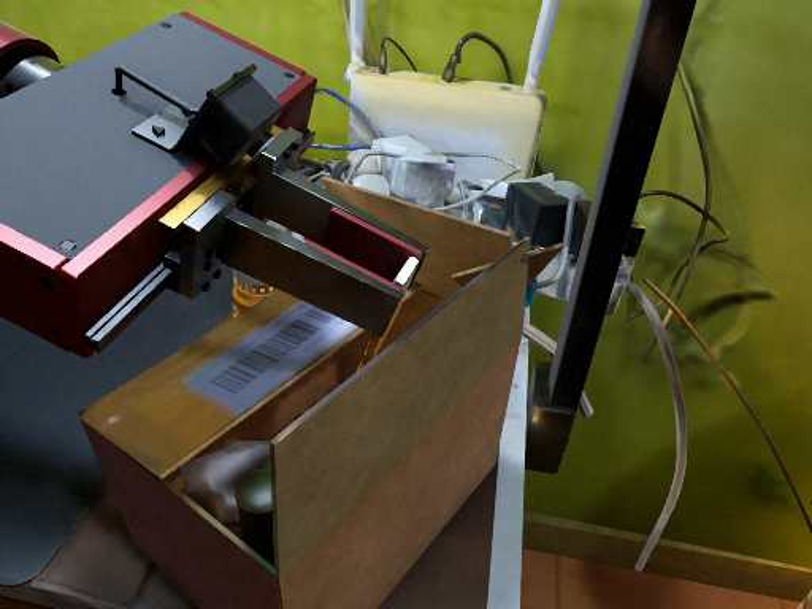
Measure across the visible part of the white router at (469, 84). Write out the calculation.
Actual size: about 20.6 cm
Edge pixels: (345, 72), (543, 92)
Apparent size = sqrt((543 - 345)^2 + (92 - 72)^2) = 199 px
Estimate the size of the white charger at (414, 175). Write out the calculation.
Actual size: about 5.9 cm
Edge pixels: (390, 175), (455, 175)
Apparent size = 455 - 390 = 65 px
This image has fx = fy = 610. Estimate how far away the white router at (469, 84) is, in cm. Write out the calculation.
Depth = focal length * actual size / apparent size = 610 * 20.6 / 199 = 63.1 cm
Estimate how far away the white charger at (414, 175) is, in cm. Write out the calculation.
Depth = focal length * actual size / apparent size = 610 * 5.9 / 65 = 55.4 cm
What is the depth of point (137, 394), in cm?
28.5
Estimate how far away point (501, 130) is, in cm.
63.8
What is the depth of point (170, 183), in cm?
21.7
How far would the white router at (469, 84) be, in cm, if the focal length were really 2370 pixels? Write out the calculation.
Depth = focal length * actual size / apparent size = 2370 * 20.6 / 199 = 245.3 cm
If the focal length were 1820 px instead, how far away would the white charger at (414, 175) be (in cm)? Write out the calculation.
Depth = focal length * actual size / apparent size = 1820 * 5.9 / 65 = 165.2 cm
